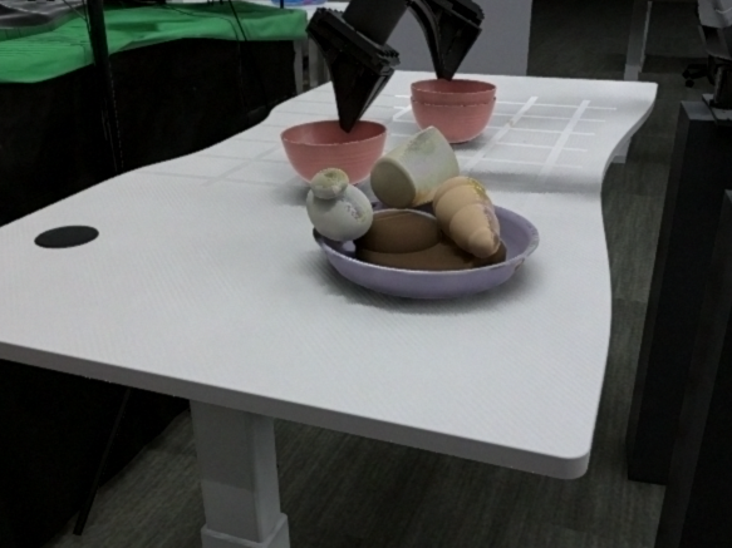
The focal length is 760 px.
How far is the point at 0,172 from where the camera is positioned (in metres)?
1.125

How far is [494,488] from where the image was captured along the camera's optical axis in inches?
56.99

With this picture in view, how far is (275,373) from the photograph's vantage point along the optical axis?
1.674 ft

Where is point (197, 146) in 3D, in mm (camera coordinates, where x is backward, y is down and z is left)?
(-1585, -264, 347)

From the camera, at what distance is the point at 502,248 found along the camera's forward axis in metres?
0.652

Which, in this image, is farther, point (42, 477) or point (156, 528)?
point (156, 528)

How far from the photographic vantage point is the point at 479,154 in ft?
3.287

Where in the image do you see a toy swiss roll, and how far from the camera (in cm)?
(431,156), 69.9 cm

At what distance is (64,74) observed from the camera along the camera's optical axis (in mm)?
1219

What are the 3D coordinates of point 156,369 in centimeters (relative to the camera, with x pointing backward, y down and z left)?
(-51.7, 6.5, 14.3)

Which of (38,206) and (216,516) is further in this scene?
(38,206)

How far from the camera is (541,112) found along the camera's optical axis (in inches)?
48.37

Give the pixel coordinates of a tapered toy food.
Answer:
(476, 221)

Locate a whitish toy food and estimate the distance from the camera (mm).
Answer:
[340,215], 620 mm

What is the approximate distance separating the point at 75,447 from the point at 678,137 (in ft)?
3.856

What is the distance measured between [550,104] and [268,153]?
0.522 m

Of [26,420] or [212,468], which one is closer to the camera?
[212,468]

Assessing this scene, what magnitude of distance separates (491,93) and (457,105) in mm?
53

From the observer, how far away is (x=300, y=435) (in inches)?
63.40

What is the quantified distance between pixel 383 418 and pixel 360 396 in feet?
0.090

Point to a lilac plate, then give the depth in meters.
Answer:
(416,287), 0.591 meters

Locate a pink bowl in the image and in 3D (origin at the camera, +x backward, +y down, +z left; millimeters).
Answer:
(461,122), at (-1007, -199, -125)
